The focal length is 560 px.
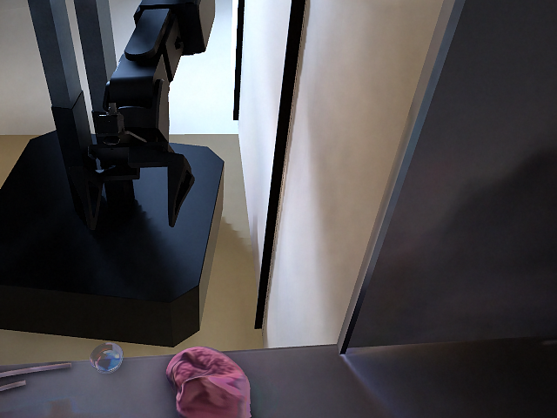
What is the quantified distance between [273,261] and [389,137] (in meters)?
0.840

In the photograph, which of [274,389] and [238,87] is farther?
[238,87]

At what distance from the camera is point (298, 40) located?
3.170 feet

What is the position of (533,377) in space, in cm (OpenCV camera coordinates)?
(34.0, 22.5, 75.4)

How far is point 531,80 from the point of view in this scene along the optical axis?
47.0 cm

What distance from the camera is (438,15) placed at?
43.2cm

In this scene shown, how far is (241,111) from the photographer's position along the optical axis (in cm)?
210.7

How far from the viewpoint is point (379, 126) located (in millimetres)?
573

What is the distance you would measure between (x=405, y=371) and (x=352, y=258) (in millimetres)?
183

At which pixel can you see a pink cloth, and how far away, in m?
(198, 371), 0.675 m

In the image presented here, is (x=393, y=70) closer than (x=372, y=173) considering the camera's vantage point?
Yes

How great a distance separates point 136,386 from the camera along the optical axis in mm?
694

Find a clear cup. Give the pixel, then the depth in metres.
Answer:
(109, 356), 0.716 metres

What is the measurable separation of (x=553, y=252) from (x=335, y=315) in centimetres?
28.3

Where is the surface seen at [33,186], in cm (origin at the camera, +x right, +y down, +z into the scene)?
(-69.8, -6.3, 160.9)

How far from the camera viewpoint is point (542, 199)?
22.99 inches

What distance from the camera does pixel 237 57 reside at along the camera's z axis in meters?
2.036

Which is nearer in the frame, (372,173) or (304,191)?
(372,173)

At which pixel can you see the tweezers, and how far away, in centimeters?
(2, 375), 68.3 centimeters

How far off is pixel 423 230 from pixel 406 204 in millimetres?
50
